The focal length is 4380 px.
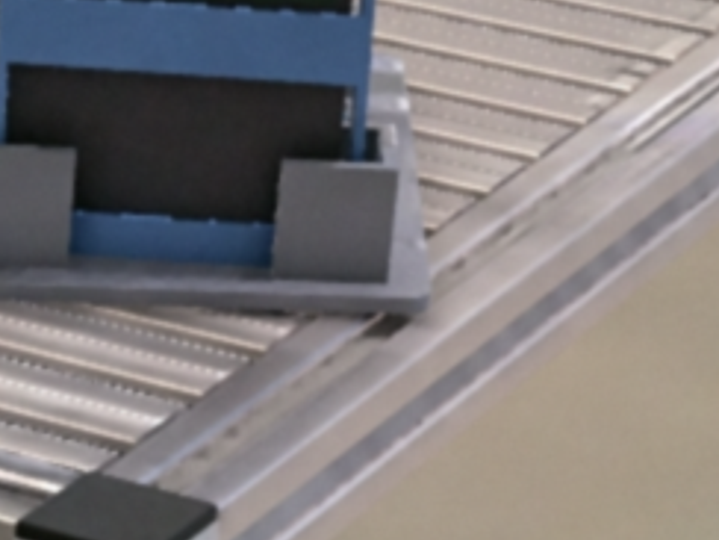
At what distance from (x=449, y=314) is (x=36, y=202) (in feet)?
0.42

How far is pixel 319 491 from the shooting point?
125.9 centimetres

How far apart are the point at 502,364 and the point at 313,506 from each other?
0.13m

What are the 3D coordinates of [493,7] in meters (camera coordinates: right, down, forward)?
(0.049, -0.095, 1.592)

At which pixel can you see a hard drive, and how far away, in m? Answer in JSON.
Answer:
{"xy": [184, 75], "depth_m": 1.294}

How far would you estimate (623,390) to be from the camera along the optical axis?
296.2 cm

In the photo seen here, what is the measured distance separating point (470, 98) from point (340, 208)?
0.21 meters

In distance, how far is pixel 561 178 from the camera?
1434 millimetres

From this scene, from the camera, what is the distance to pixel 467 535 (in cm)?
273.1

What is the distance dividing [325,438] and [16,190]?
0.434 feet

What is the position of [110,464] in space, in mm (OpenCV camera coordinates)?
(-68, 53, 1203)

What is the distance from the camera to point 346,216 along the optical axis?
130.4 cm

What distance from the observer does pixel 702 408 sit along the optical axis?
2.94 m

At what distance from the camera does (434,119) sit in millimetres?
1476

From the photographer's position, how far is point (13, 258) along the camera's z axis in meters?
1.31
